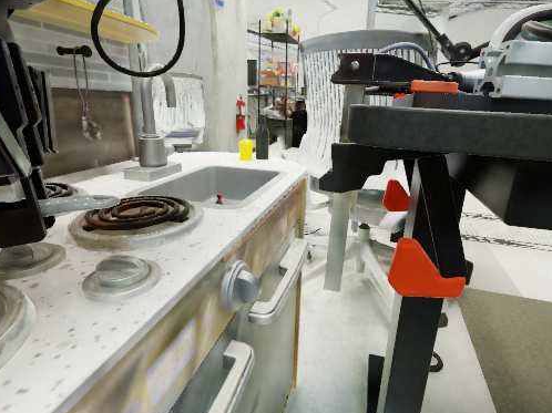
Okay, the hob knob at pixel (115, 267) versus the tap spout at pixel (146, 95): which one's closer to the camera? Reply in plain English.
Of the two, the hob knob at pixel (115, 267) and the tap spout at pixel (146, 95), the one nearest the camera is the hob knob.
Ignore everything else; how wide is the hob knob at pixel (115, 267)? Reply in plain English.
From the image, the width of the hob knob at pixel (115, 267) is estimated at 24 mm.
